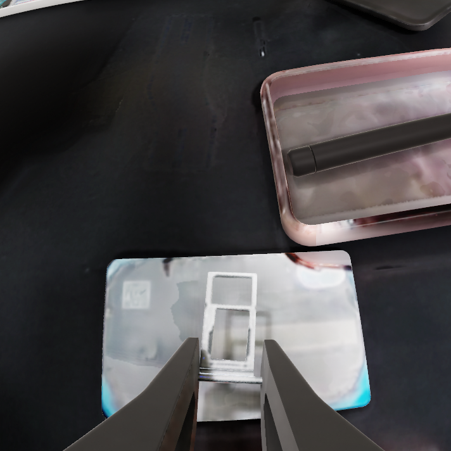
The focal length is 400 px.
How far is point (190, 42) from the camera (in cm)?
19.7
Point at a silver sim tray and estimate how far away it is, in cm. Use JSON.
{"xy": [228, 369], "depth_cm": 10.5}
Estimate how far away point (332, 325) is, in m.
0.13
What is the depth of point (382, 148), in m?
0.14
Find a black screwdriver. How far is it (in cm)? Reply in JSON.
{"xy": [400, 139], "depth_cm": 14.3}
